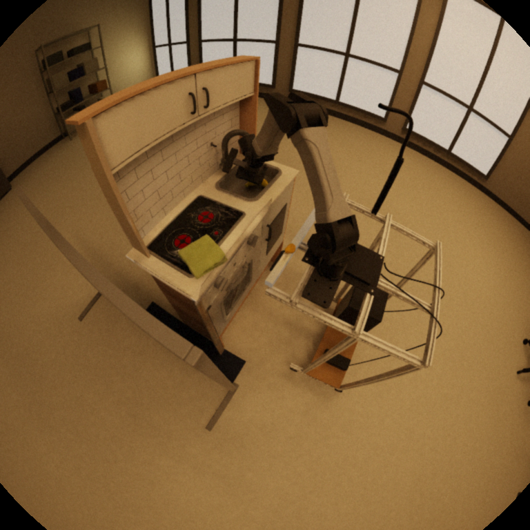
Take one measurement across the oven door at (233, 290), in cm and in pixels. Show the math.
True span ≈ 33.1 cm
Edge pixels: (212, 323), (260, 251)
Span in the image = √((260 - 212)² + (323 - 251)²) = 87 px
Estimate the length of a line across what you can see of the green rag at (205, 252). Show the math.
True span ≈ 10.3 cm
Edge pixels: (187, 266), (217, 244)
Span in the image = √((217 - 187)² + (266 - 244)²) = 37 px
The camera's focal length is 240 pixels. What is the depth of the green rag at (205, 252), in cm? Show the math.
Distance from the camera = focal length · true span / span in the image = 240 · 10.3 / 37 = 66.8 cm
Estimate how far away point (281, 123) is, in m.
0.425
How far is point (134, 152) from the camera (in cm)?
42.4
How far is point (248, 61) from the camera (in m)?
0.565
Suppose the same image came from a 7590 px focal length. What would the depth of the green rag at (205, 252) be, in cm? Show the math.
Distance from the camera = focal length · true span / span in the image = 7590 · 10.3 / 37 = 2112.9 cm
